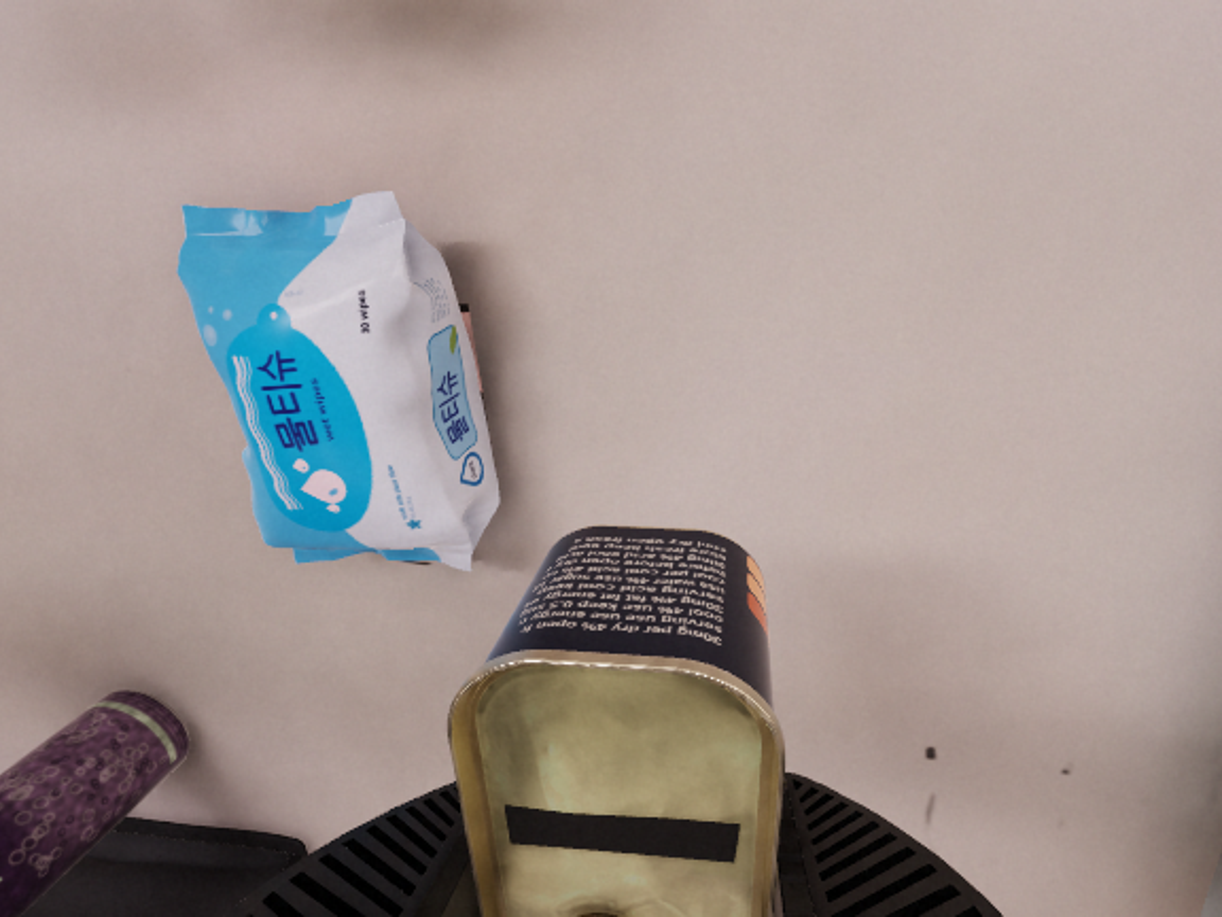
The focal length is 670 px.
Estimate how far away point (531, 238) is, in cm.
24.5
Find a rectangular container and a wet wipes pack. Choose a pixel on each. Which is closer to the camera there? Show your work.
Rectangular container: at (592, 684), depth ≈ 10.8 cm
Wet wipes pack: at (348, 366), depth ≈ 21.6 cm
Comparison: 10.8 < 21.6
Closer: rectangular container
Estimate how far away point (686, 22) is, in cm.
21.2
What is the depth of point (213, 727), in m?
0.378
